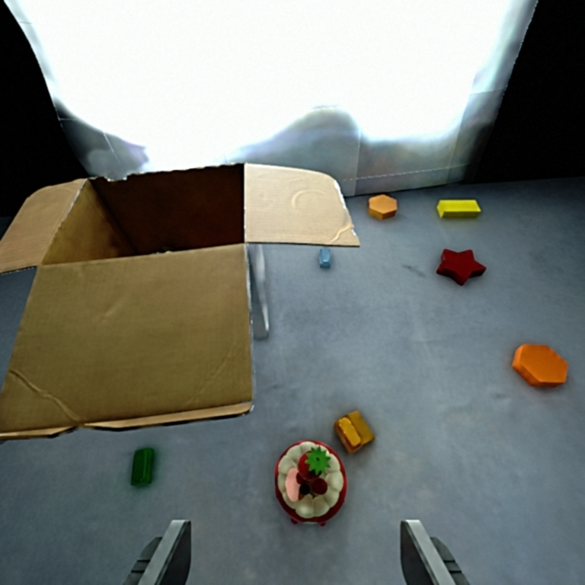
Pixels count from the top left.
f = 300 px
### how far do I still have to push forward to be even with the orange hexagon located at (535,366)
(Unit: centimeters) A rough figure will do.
21 cm ahead.

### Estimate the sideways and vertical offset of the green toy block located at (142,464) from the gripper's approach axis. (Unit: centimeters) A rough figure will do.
Move 15 cm left and 7 cm down.

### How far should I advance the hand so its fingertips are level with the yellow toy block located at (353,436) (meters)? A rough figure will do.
0.17 m along the approach axis.

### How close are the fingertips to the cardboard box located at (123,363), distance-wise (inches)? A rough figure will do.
Approximately 6 in.

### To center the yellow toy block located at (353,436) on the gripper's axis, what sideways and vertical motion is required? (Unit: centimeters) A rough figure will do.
You'd move 6 cm right and 4 cm down.

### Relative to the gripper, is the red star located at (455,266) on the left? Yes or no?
No

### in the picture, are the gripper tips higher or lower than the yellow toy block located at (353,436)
In the picture, the gripper tips appear lower than the yellow toy block located at (353,436).

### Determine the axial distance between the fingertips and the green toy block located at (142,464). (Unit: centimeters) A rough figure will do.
Estimated 17 cm.

